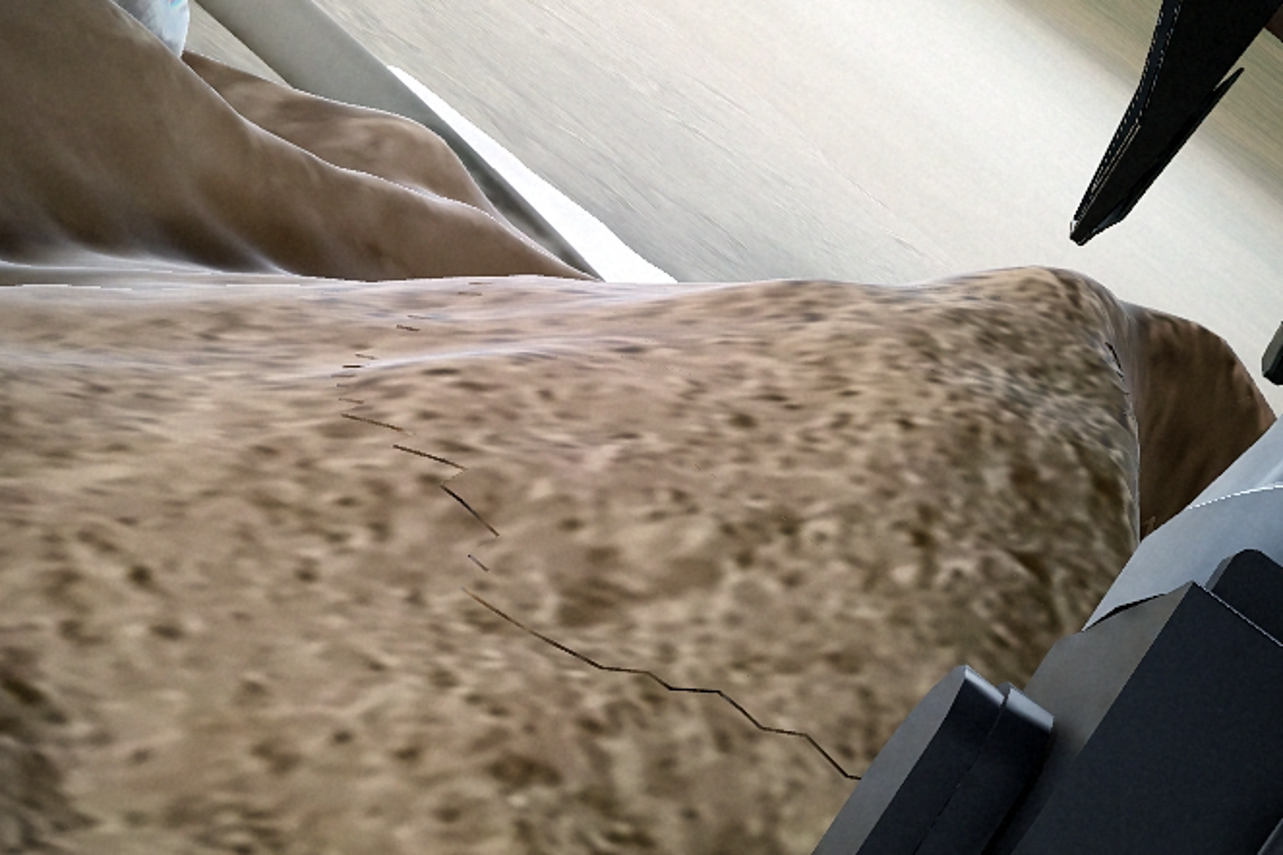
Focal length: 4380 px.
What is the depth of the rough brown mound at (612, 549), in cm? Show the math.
True span ~ 7.4 cm
Edges: (489, 483), (771, 635)
Apparent span = sqrt((771 - 489)**2 + (635 - 483)**2) = 320 px
Distance from the camera = focal length * true span / apparent span = 4380 * 7.4 / 320 = 101.3 cm
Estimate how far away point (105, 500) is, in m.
0.976
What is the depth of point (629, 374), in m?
1.041
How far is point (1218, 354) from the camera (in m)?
1.160
